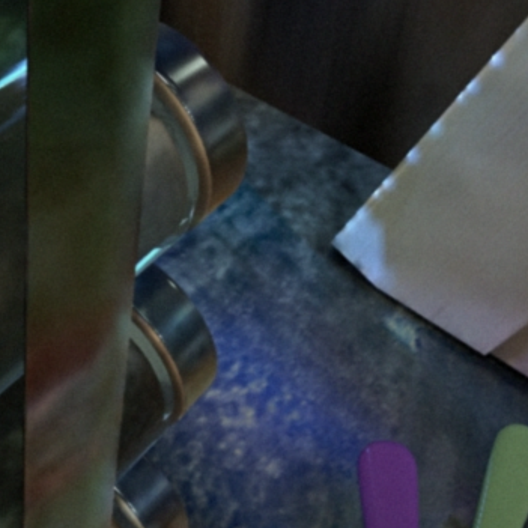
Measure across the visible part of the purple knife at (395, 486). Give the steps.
Real span ≈ 2.2 cm
Edge pixels: (359, 486), (417, 486)
Span in the image = 417 − 359 = 58 px
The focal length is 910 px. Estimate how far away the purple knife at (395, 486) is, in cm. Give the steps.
Depth = focal length × real span ÷ span in the image = 910 × 2.2 ÷ 58 = 34.5 cm
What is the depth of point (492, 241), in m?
0.388
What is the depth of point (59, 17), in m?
0.104
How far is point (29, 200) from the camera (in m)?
0.114
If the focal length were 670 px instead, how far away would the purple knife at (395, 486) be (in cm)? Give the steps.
Depth = focal length × real span ÷ span in the image = 670 × 2.2 ÷ 58 = 25.4 cm
